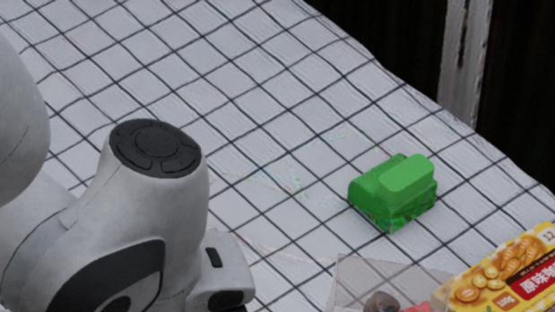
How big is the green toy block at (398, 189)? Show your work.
Actual size: about 8.7 cm
Endpoints: (363, 212), (434, 167)
Size in the image = sqrt((434 - 363)^2 + (212 - 167)^2) = 84 px
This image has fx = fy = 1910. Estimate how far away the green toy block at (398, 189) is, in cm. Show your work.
Depth = focal length * actual size / size in the image = 1910 * 8.7 / 84 = 197.8 cm
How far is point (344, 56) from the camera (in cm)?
205.2
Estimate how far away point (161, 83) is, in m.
2.007
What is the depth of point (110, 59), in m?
2.024
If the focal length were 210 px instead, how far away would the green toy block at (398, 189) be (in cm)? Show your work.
Depth = focal length * actual size / size in the image = 210 * 8.7 / 84 = 21.7 cm
